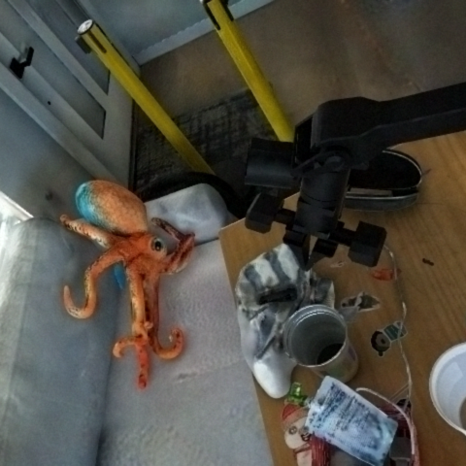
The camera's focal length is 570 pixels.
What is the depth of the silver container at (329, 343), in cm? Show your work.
Real size ≈ 12.9 cm
Edges: (288, 320), (358, 360)
Size in the image = √((358 − 288)² + (360 − 320)²) = 81 px
Distance from the camera = focal length × real size / size in the image = 570 × 12.9 / 81 = 90.8 cm
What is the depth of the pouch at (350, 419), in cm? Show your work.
Real size ≈ 7.5 cm
Edges: (337, 446), (362, 397)
Size in the image = √((362 − 337)² + (446 − 397)²) = 55 px
Distance from the camera = focal length × real size / size in the image = 570 × 7.5 / 55 = 77.7 cm
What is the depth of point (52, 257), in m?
1.797
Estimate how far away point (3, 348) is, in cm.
160.0
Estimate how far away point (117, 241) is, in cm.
178.6
